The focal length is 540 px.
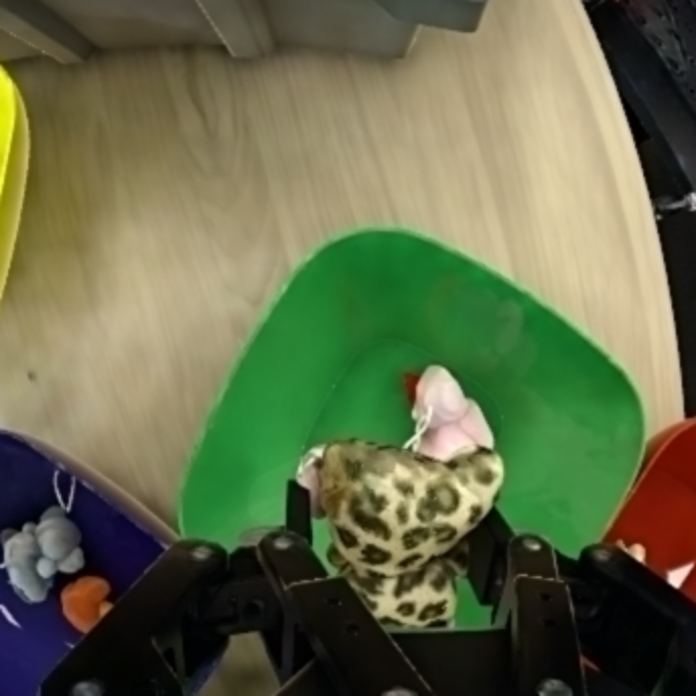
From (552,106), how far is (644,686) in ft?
1.034

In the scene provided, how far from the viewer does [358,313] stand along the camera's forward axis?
0.959 feet

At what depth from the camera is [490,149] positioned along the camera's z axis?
306 mm

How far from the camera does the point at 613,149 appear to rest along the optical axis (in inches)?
12.06

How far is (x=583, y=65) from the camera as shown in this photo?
0.301 meters

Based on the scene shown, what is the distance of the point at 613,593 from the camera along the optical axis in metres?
0.121

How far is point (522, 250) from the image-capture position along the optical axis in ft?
1.023

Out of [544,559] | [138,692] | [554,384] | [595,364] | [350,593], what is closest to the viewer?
[138,692]

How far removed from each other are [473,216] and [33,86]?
11.88 inches

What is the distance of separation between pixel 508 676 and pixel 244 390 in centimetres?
19.6

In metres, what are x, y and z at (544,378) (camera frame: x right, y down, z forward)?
(0.108, 0.014, 0.284)

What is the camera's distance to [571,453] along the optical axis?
0.280 metres

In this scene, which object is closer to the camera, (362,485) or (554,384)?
(362,485)

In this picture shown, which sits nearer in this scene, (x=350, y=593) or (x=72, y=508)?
(x=350, y=593)

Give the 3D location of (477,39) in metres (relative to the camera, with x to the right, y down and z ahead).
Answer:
(0.084, -0.196, 0.300)

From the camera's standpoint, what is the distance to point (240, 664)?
1.097 ft

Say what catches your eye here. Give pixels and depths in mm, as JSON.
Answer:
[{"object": "leopard plush toy", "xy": [372, 512], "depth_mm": 136}, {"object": "grey plush toy", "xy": [39, 559], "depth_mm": 283}]

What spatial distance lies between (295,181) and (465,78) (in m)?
0.125
